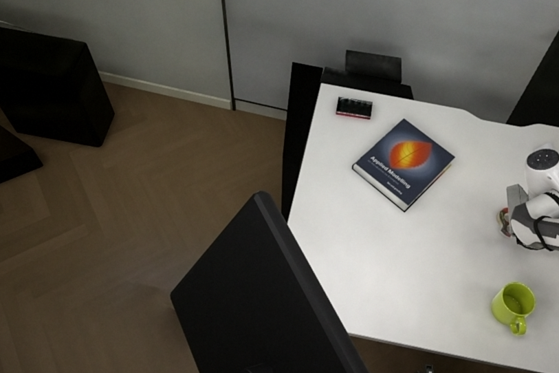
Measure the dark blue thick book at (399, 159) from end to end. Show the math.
Physical size ~ 20.7 cm
Opposite edges: (380, 139), (428, 188)
Size in pixels = sqrt((428 - 380)**2 + (188 - 139)**2) = 69 px
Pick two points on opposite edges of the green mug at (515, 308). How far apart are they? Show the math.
Physical size ~ 11.9 cm
Opposite edges: (502, 324), (530, 290)
Size in pixels = sqrt((530 - 502)**2 + (324 - 290)**2) = 44 px
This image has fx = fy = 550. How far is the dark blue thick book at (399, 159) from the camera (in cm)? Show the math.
Distance from the camera = focal length * physical size / size in pixels = 550 * 20.7 / 69 = 165.0 cm
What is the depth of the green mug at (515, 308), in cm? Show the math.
Distance from the camera = focal length * physical size / size in pixels = 550 * 11.9 / 44 = 148.8 cm
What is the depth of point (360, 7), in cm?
201.4
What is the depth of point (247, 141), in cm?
261.0
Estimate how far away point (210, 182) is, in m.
2.472
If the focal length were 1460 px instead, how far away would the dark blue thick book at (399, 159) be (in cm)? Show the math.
Distance from the camera = focal length * physical size / size in pixels = 1460 * 20.7 / 69 = 438.0 cm
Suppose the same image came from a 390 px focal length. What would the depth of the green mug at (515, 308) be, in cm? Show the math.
Distance from the camera = focal length * physical size / size in pixels = 390 * 11.9 / 44 = 105.5 cm
